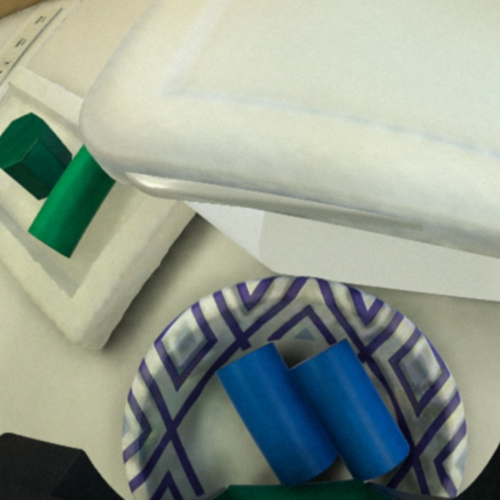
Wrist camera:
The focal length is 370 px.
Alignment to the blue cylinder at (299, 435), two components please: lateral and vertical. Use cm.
0.3 cm to the right, then 2.9 cm up.
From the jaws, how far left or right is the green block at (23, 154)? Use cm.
14.7 cm to the left.
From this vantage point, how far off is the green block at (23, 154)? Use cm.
15.5 cm.
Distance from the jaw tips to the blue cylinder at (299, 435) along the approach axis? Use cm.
0.8 cm.
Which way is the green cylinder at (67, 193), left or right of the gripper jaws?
Left.
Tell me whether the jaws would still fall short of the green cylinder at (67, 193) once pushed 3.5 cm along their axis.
Yes.
